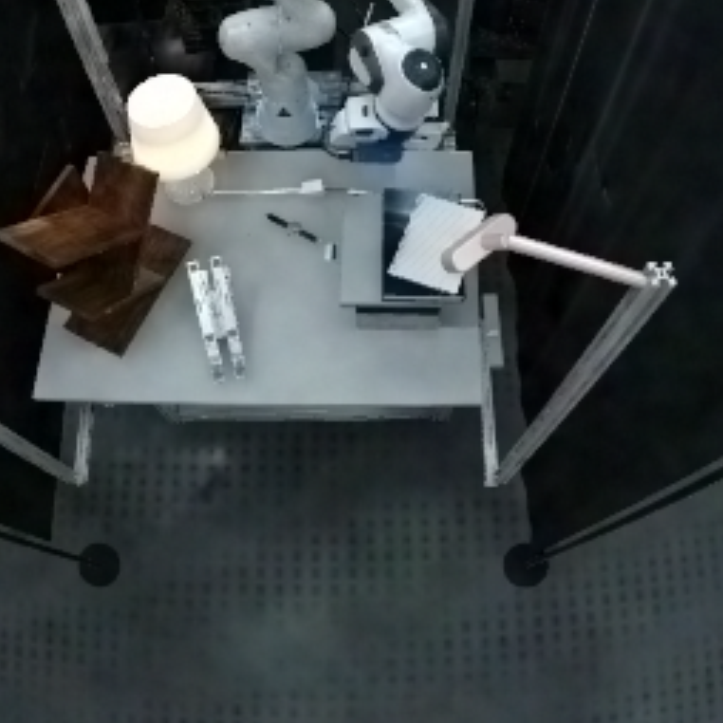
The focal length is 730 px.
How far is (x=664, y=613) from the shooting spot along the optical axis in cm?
203.8

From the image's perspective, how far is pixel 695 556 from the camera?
2098mm

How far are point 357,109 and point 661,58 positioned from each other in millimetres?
515

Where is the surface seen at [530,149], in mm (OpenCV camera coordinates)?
(512, -642, 2092)

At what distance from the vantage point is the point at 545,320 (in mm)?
1917

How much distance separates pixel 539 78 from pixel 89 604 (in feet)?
6.865

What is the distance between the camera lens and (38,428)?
1694 mm

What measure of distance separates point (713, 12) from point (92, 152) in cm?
176.2

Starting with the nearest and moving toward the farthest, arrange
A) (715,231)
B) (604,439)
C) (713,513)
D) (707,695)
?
(715,231) < (604,439) < (707,695) < (713,513)

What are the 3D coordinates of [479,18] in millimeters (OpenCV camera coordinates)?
(402, -1185, 2291)

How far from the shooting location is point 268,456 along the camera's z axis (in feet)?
7.351

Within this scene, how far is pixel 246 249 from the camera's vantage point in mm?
1524

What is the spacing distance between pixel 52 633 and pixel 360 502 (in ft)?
3.497

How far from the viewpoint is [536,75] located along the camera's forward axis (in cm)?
197.2

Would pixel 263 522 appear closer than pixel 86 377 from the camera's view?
No

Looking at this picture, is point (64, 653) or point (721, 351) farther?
point (64, 653)

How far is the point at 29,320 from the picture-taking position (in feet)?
5.437

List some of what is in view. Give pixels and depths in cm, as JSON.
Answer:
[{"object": "blue book", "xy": [399, 291], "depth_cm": 132.1}, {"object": "brown wooden shelf", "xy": [112, 226], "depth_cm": 126.6}, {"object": "white glowing lamp", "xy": [163, 118], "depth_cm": 130.3}]
